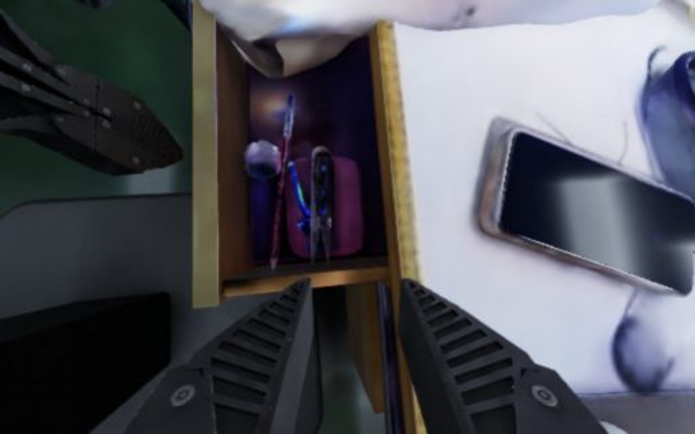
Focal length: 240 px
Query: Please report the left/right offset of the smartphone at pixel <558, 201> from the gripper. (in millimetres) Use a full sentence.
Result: With respect to the gripper tips, the lateral displacement of the smartphone is 133 mm to the right.
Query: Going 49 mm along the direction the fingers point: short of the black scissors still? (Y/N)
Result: Y
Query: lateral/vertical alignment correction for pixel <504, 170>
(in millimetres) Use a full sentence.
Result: For the TCP to aim directly at pixel <504, 170>, the required in-plane correction is 96 mm to the right and 50 mm up.
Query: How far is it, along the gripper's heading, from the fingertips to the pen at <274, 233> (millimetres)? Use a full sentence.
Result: The remaining forward travel before the fingers are even with the pen at <274, 233> is 152 mm.
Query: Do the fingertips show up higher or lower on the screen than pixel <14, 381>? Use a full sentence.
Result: The fingertips are higher in the shot.
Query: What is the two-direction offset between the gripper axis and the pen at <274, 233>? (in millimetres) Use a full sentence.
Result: The sideways and vertical offset from the gripper's axis to the pen at <274, 233> is 81 mm to the left and 26 mm down.
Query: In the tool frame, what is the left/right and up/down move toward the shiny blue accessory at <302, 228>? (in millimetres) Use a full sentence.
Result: To line the gripper up with the shiny blue accessory at <302, 228> in its own frame, it should move 47 mm to the left and 12 mm down.
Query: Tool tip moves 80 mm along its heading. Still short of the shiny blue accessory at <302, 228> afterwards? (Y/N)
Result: Y
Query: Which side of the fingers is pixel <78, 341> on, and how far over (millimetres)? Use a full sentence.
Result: I need to move sideways to line up with pixel <78, 341>, and the move is 337 mm to the left.
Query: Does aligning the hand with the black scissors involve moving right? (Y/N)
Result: N
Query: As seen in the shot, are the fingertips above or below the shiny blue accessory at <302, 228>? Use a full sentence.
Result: The fingertips appear below the shiny blue accessory at <302, 228> in the shot.
